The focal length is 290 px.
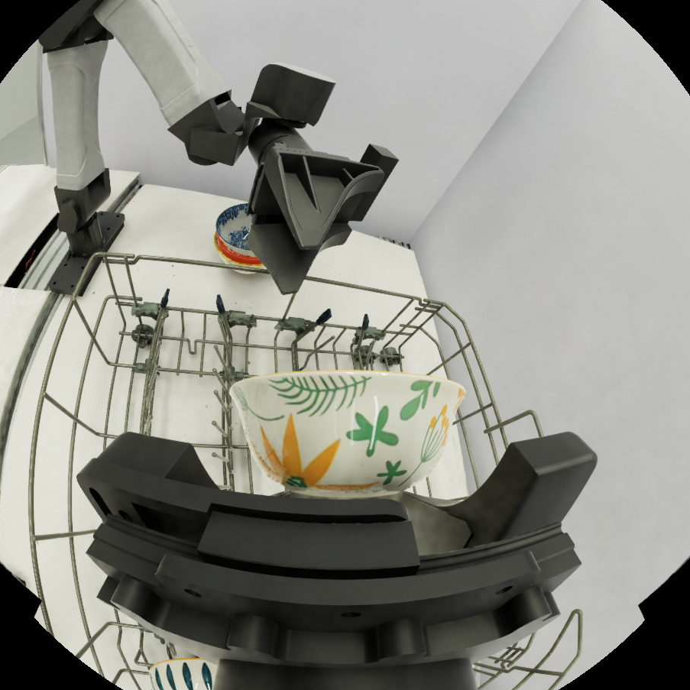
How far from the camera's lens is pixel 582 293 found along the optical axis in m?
0.306

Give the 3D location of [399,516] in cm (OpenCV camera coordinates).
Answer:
(0.8, 2.4, 3.6)

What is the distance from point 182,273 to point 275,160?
343mm

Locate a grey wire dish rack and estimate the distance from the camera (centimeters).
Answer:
(387, 357), 45.5 centimeters

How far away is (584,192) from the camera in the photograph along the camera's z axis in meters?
0.288

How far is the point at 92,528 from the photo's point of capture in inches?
7.74

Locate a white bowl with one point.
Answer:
(297, 451)

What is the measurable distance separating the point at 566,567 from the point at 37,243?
0.775 meters

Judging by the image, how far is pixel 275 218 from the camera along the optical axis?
0.247 meters

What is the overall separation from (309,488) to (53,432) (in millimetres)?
380

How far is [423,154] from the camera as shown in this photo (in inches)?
21.29

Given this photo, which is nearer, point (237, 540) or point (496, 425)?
point (237, 540)

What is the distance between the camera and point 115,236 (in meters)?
0.386

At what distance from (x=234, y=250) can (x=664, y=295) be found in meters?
0.586

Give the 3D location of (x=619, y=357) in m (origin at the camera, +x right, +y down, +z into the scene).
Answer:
(0.343, 0.021, 0.248)

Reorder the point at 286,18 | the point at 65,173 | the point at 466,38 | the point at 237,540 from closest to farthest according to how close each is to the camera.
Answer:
the point at 237,540
the point at 65,173
the point at 286,18
the point at 466,38

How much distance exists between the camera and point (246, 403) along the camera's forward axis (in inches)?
4.55

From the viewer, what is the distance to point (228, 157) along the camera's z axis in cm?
22.6

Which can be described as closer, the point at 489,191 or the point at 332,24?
the point at 332,24
